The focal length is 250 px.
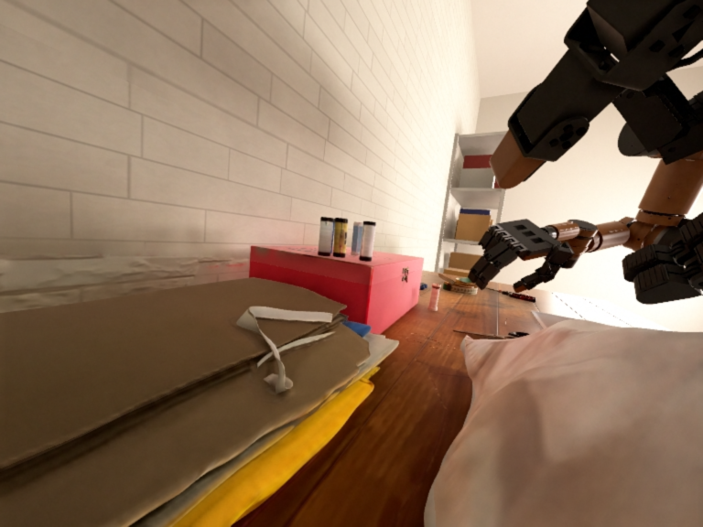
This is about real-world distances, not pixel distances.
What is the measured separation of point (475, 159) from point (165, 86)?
7.787 ft

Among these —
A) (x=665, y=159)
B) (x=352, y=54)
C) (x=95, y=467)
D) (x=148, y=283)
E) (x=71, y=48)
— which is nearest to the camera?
(x=95, y=467)

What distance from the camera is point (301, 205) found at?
62.5cm

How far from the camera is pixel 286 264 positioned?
37.4 cm

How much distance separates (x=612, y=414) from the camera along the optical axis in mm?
101

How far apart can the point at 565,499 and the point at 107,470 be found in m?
0.152

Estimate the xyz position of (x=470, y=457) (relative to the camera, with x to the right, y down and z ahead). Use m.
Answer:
(0.056, 0.091, 0.119)

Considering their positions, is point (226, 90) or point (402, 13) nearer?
point (226, 90)

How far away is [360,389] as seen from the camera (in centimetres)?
20.9

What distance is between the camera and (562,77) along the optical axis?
12.9 centimetres

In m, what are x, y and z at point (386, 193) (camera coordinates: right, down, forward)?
(0.148, -0.294, 1.062)

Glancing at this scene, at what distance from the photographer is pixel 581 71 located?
0.120 metres

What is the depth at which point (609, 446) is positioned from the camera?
3.42 inches

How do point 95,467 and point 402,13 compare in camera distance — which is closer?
point 95,467

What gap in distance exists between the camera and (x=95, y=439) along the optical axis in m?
0.096

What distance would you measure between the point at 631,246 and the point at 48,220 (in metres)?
1.376

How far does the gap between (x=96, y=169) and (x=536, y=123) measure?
0.444 meters
